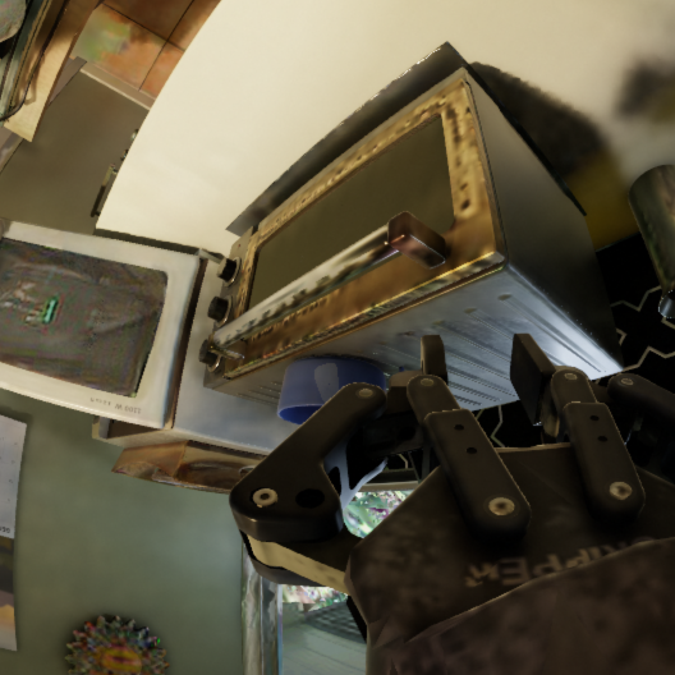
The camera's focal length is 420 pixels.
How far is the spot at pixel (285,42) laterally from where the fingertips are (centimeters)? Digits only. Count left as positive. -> 14.2
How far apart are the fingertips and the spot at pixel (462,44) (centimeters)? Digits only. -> 33.1
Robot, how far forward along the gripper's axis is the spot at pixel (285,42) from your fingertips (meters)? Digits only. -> 0.255
